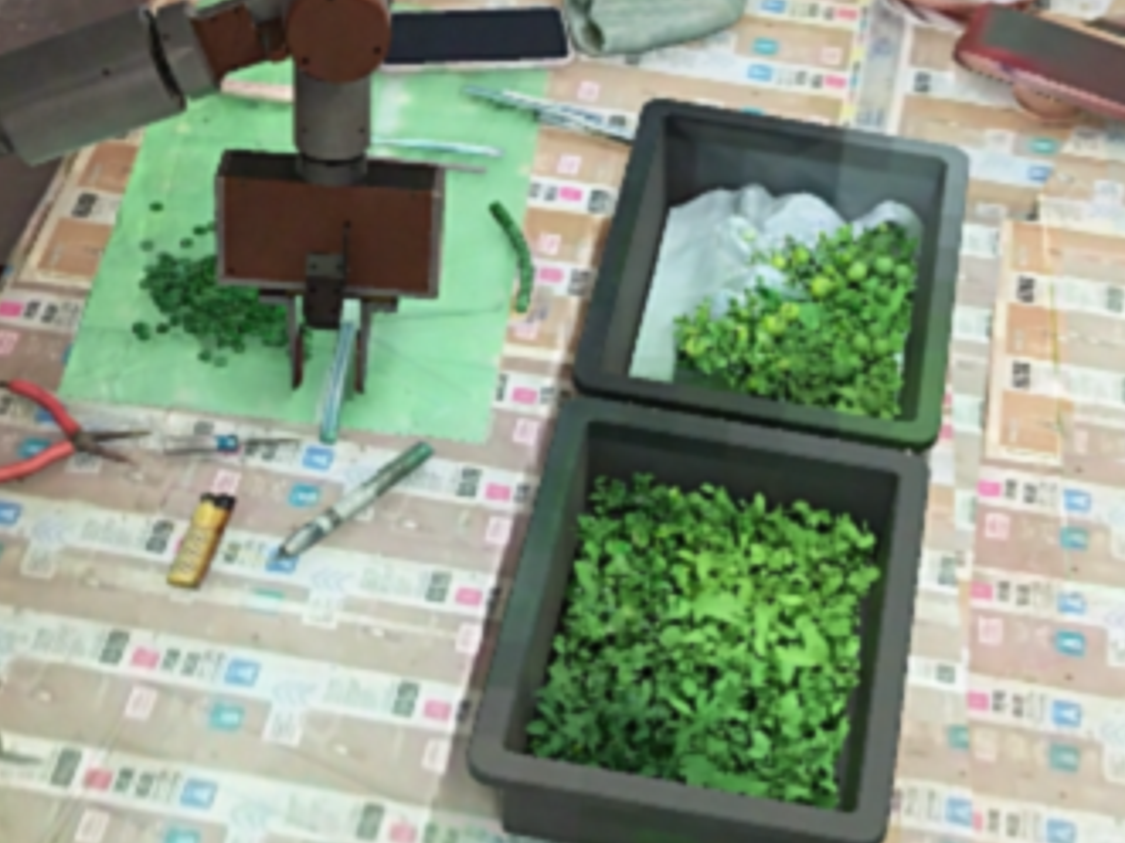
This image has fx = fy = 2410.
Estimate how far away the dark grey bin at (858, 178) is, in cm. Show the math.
True size ≈ 25.2 cm
Edges: (605, 244), (954, 302)
Apparent size = √((954 − 605)² + (302 − 244)²) = 354 px
Distance from the camera = focal length × true size ÷ apparent size = 2410 × 25.2 ÷ 354 = 171.6 cm
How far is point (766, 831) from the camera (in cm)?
139.8
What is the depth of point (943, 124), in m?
2.000
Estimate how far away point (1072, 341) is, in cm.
183.1
